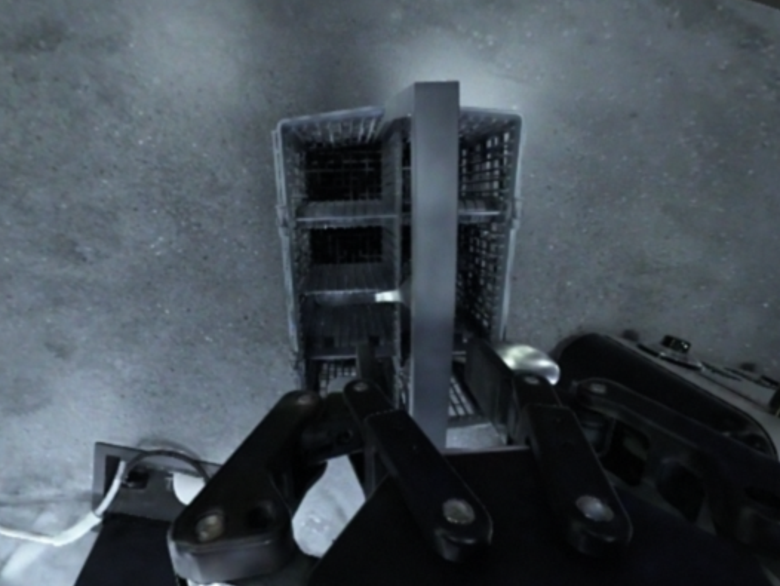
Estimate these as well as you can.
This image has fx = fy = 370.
To line the gripper up with the black power cord, it needs to move 293 mm to the left.
From the end effector fingertips to the point at x=687, y=33 it is 380 mm.
Measured left/right from the fingertips, the point at x=568, y=295 sits 196 mm to the right.
Aiming the end effector at the black power cord requires, in the camera image, a move down.
